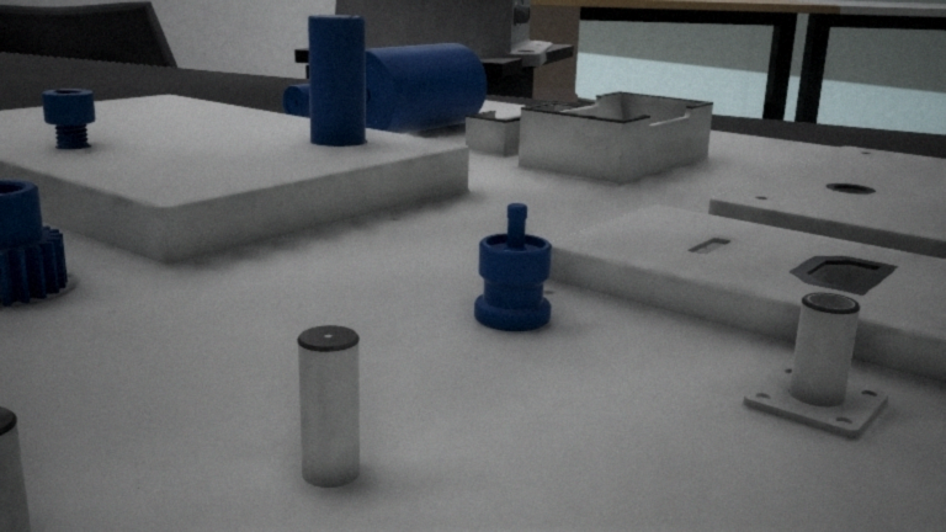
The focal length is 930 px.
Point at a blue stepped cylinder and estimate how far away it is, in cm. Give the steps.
Location: (508, 307)
Opposite edges: (513, 203), (513, 331)
Apparent size = 331 − 203 = 128 px
Actual size ≈ 2.3 cm
Distance = focal length × actual size ÷ apparent size = 930 × 2.3 ÷ 128 = 16.7 cm
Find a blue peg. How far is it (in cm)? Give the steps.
Location: (325, 48)
Opposite edges: (336, 14), (336, 146)
Apparent size = 146 − 14 = 132 px
Actual size ≈ 3.7 cm
Distance = focal length × actual size ÷ apparent size = 930 × 3.7 ÷ 132 = 26.1 cm
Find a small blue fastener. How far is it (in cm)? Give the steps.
Location: (64, 110)
Opposite edges: (67, 88), (72, 148)
Apparent size = √((72 − 67)² + (148 − 88)²) = 60 px
Actual size ≈ 1.7 cm
Distance = focal length × actual size ÷ apparent size = 930 × 1.7 ÷ 60 = 26.4 cm
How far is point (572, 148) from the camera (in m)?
0.30
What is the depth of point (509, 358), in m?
0.16
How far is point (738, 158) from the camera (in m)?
0.34
